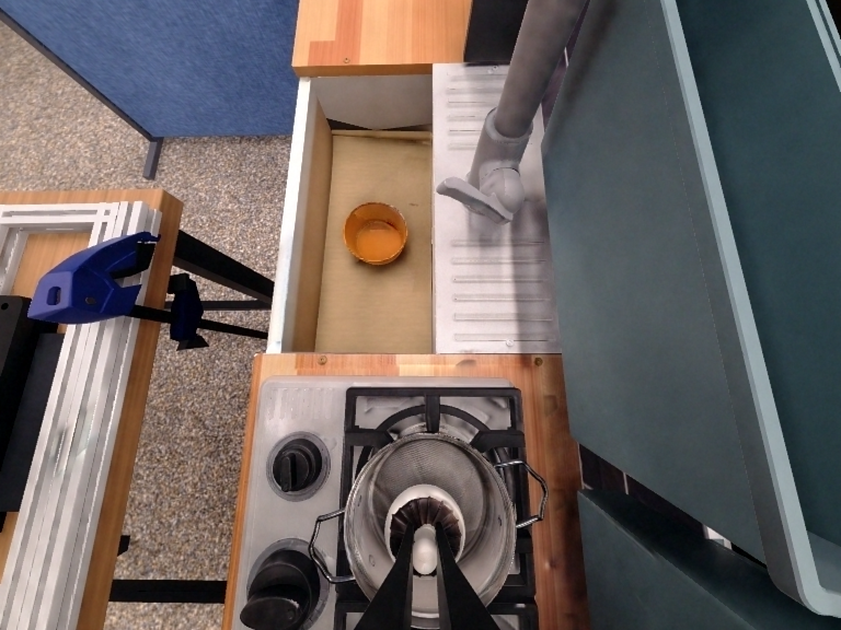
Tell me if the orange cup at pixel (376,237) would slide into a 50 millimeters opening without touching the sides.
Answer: Nope
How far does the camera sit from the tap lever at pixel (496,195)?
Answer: 194 millimeters
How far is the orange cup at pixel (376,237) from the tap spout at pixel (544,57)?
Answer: 250 millimeters
